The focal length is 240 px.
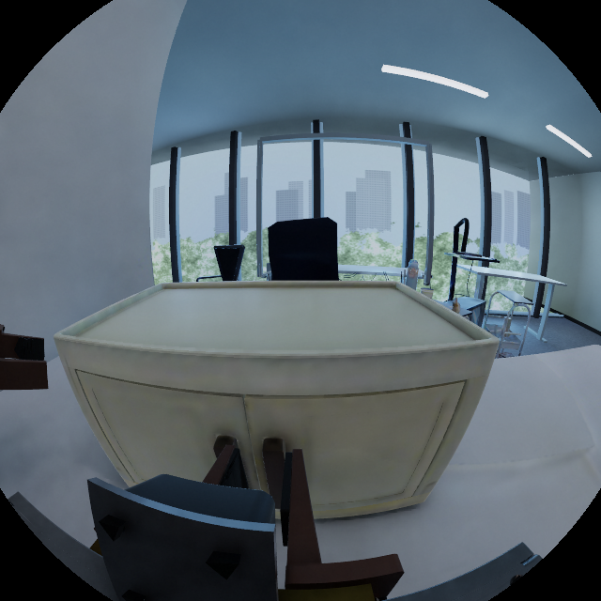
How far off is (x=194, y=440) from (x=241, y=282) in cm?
19.6

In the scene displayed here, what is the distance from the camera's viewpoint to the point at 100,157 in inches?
19.60

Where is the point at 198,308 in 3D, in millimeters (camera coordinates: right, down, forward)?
(-92, 7, 207)

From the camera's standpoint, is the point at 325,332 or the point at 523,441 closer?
the point at 325,332

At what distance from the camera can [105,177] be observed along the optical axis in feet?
1.799

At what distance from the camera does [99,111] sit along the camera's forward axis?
16.41 inches

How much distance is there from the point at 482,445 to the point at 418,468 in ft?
0.591

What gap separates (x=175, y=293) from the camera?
0.265 m

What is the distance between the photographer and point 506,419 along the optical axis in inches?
9.77

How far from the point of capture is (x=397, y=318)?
0.180 metres

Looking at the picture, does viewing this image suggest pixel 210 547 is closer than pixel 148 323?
Yes

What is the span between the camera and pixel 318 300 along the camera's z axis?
0.761ft

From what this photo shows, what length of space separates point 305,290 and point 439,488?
0.275 m

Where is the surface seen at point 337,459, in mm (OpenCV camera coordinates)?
(24, 101, 132)

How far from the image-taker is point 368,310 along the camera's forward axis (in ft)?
0.663

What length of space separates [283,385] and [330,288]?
0.600 ft
